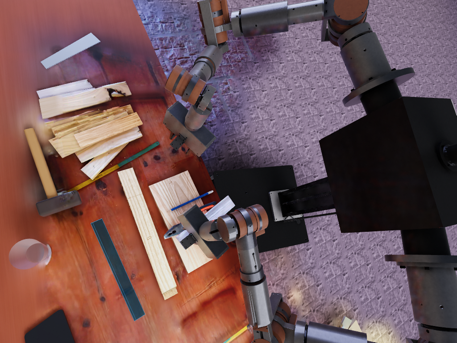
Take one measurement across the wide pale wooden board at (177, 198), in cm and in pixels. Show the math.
Physical span ≈ 14.5 cm
Opposite edges: (157, 208), (197, 190)
Span in pixels = sqrt((197 - 157)^2 + (208 - 190)^2) = 44 px
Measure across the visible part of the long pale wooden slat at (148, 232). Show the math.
Physical span ≈ 39.5 cm
Opposite edges: (125, 169), (169, 289)
Span in pixels = sqrt((169 - 125)^2 + (289 - 169)^2) = 128 px
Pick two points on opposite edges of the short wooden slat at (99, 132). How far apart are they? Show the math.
Physical span ≈ 20.3 cm
Opposite edges: (77, 141), (139, 118)
Span in pixels = sqrt((139 - 77)^2 + (141 - 118)^2) = 66 px
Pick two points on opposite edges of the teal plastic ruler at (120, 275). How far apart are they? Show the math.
Physical span ≈ 31.3 cm
Opposite edges: (96, 220), (139, 317)
Span in pixels = sqrt((139 - 96)^2 + (317 - 220)^2) = 106 px
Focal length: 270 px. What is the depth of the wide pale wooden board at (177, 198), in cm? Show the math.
Depth = focal length * physical span / span in pixels = 270 * 14.5 / 44 = 89.0 cm
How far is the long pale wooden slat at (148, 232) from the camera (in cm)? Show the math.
Depth = focal length * physical span / span in pixels = 270 * 39.5 / 128 = 83.3 cm
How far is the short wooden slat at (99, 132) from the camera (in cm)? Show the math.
Depth = focal length * physical span / span in pixels = 270 * 20.3 / 66 = 83.0 cm
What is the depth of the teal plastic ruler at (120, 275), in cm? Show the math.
Depth = focal length * physical span / span in pixels = 270 * 31.3 / 106 = 79.7 cm
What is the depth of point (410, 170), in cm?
58.2
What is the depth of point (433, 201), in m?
0.545
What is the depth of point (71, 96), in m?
0.863
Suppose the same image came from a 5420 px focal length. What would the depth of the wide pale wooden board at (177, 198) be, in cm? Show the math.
Depth = focal length * physical span / span in pixels = 5420 * 14.5 / 44 = 1786.1 cm
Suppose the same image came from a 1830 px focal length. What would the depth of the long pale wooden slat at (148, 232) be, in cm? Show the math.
Depth = focal length * physical span / span in pixels = 1830 * 39.5 / 128 = 564.7 cm
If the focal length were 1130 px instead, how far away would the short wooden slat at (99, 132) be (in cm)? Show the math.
Depth = focal length * physical span / span in pixels = 1130 * 20.3 / 66 = 347.6 cm
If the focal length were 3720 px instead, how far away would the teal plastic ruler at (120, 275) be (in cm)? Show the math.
Depth = focal length * physical span / span in pixels = 3720 * 31.3 / 106 = 1098.5 cm
